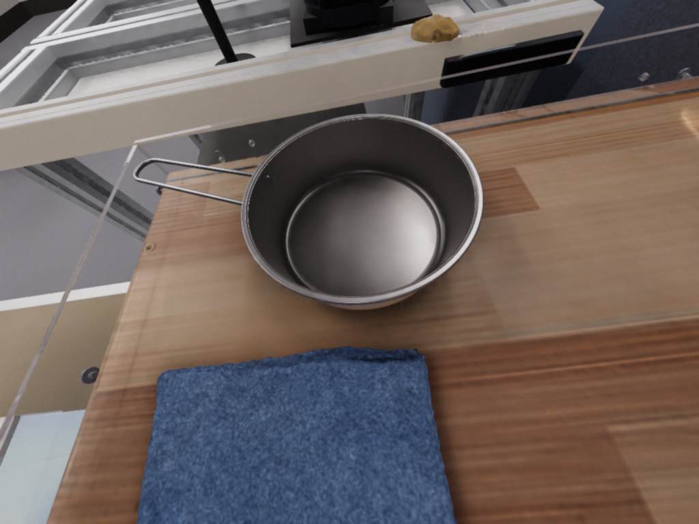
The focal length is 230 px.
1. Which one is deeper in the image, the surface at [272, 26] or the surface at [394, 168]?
The surface at [272, 26].
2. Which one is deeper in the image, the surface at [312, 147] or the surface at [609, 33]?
The surface at [609, 33].
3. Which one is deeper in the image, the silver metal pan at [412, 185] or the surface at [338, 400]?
The silver metal pan at [412, 185].
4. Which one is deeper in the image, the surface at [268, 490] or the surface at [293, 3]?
The surface at [293, 3].
